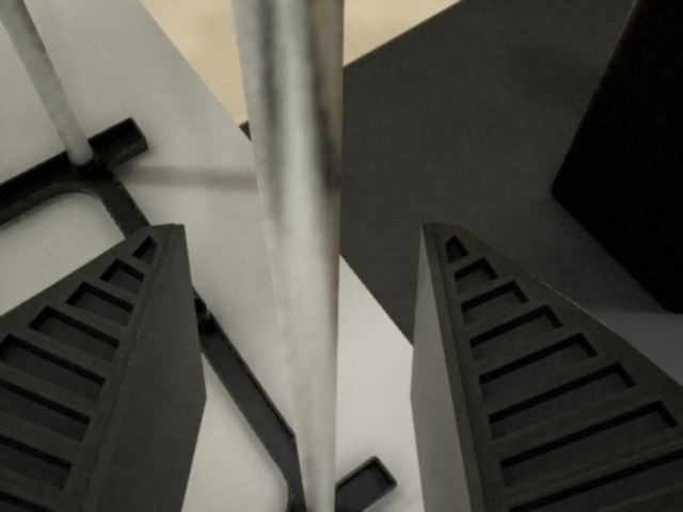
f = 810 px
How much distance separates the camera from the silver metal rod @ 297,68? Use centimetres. 6.5 cm
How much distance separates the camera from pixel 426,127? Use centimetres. 71.3 cm
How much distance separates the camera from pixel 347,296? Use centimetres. 31.1 cm
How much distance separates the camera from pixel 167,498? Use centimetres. 8.4 cm
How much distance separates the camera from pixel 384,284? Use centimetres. 64.3 cm
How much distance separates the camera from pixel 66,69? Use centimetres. 36.0 cm
